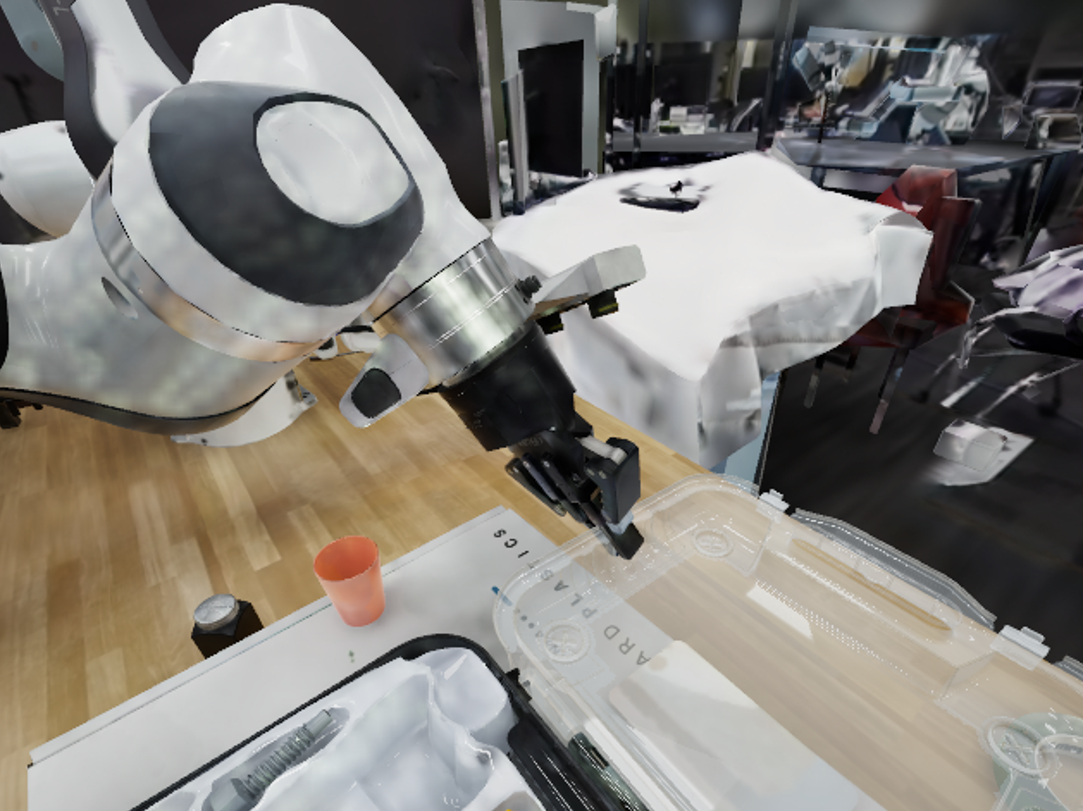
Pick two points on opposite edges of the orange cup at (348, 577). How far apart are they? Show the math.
Actual size ≈ 6.0 cm
Edges: (343, 537), (355, 626)
Size in pixels = √((355 − 343)² + (626 − 537)²) = 90 px
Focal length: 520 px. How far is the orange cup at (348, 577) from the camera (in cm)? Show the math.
Depth = focal length × actual size ÷ size in pixels = 520 × 6.0 ÷ 90 = 34.7 cm
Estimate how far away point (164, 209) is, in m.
0.169
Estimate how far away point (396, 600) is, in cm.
37.6
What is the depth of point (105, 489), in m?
0.670
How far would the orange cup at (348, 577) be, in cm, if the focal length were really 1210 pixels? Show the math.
Depth = focal length × actual size ÷ size in pixels = 1210 × 6.0 ÷ 90 = 80.7 cm
